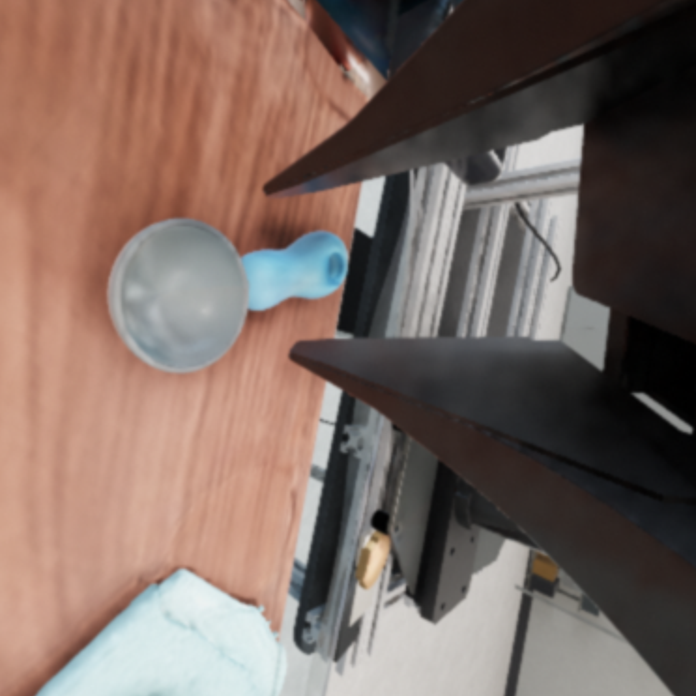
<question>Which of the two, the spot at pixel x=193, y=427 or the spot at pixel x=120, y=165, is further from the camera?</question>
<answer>spot at pixel x=193, y=427</answer>
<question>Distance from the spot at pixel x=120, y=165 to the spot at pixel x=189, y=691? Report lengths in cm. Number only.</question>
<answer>15.6</answer>
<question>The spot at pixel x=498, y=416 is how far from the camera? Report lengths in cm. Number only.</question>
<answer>7.1</answer>
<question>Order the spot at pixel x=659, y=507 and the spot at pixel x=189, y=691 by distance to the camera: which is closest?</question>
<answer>spot at pixel x=659, y=507</answer>
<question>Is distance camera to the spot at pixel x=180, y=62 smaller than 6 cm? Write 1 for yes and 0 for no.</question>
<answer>0</answer>
